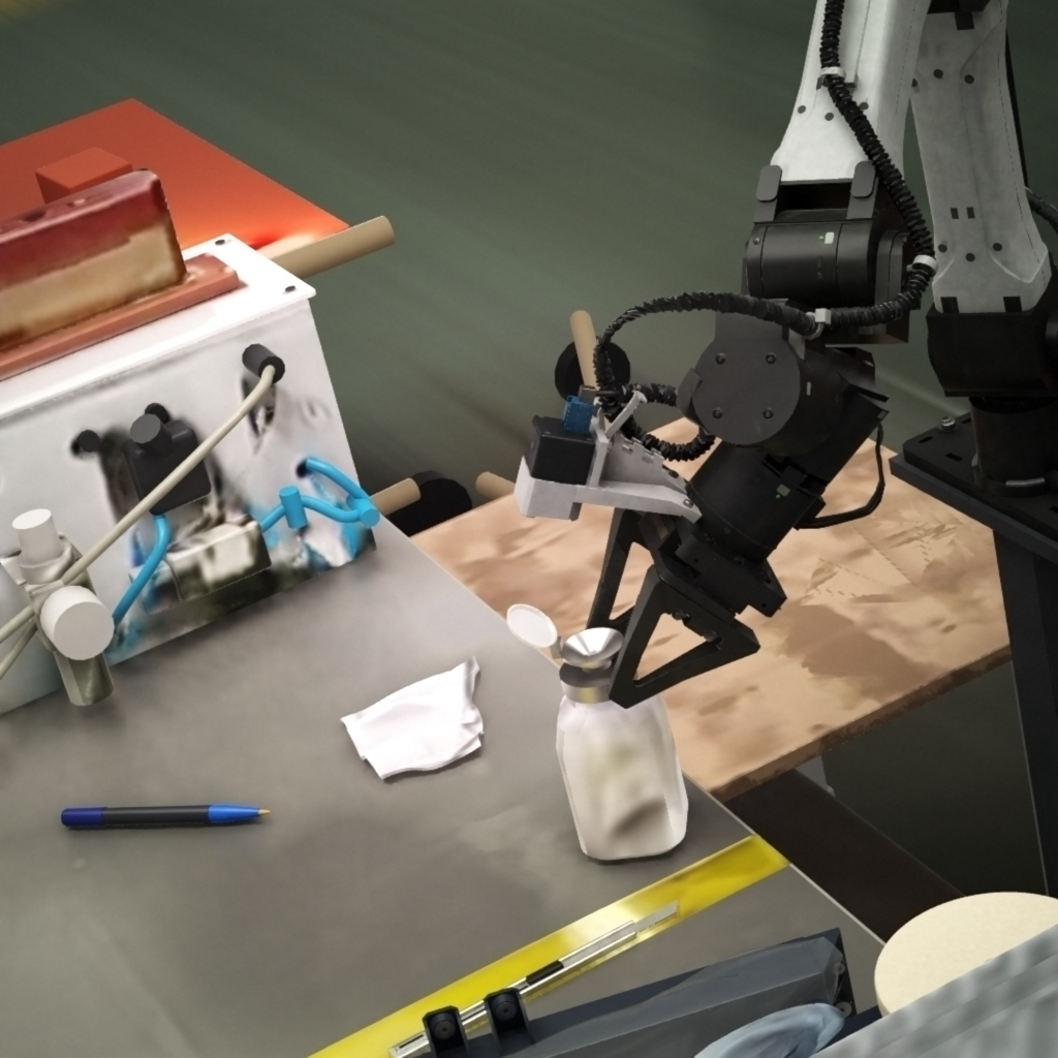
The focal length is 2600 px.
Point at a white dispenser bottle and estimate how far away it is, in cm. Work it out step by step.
Location: (633, 811)
Endpoints: (565, 786), (678, 760)
Apparent span = √((678 - 565)² + (786 - 760)²) = 116 px
Real span ≈ 6.5 cm
Depth = focal length · real span / apparent span = 2600 · 6.5 / 116 = 145.7 cm
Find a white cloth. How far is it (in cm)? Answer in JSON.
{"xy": [400, 733], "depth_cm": 156.1}
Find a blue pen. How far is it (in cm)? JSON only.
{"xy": [117, 815], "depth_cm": 154.7}
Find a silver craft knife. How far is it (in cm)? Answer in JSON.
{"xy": [594, 947], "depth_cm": 134.3}
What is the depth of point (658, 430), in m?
2.26
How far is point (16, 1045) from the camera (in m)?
1.38
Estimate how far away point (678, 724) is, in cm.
184.1
